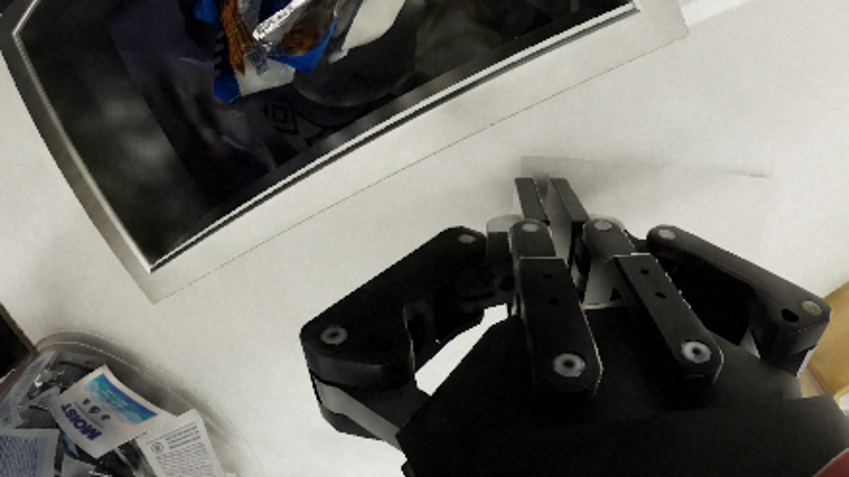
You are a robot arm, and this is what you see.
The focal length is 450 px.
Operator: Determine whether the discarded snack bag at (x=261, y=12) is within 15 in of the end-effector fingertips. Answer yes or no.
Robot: yes
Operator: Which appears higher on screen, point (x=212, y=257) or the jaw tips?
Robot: the jaw tips
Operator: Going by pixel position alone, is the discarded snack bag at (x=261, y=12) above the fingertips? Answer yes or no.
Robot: yes
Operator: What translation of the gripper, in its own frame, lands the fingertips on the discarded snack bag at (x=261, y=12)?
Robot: left 6.9 in, then up 3.0 in, then forward 6.7 in
